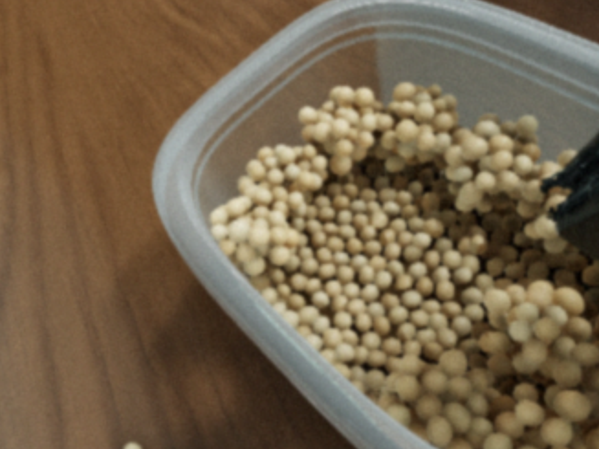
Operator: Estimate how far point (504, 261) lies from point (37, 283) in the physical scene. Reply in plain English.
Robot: I get 0.190 m.
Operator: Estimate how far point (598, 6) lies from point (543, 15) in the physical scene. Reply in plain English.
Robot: I get 0.020 m.
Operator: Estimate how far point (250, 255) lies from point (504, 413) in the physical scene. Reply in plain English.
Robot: I get 0.085 m.
